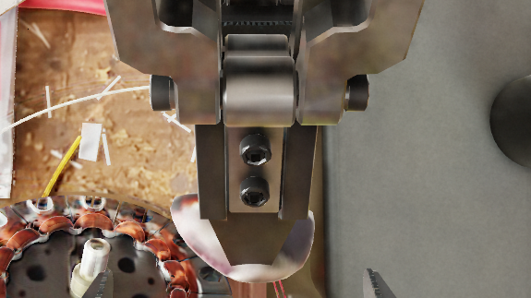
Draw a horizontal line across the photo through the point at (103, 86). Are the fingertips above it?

No.

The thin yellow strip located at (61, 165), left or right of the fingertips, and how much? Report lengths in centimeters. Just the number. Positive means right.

-9.7

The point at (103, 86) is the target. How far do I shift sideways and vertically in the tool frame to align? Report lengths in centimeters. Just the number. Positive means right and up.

[-7.5, -7.0]

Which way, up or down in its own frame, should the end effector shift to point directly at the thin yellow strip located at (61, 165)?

down

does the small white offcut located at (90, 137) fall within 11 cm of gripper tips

No.

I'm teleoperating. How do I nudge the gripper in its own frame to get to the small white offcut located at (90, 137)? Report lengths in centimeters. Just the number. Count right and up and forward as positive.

[-8.2, -9.2, 19.4]

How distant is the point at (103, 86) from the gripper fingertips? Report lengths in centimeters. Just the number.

23.7

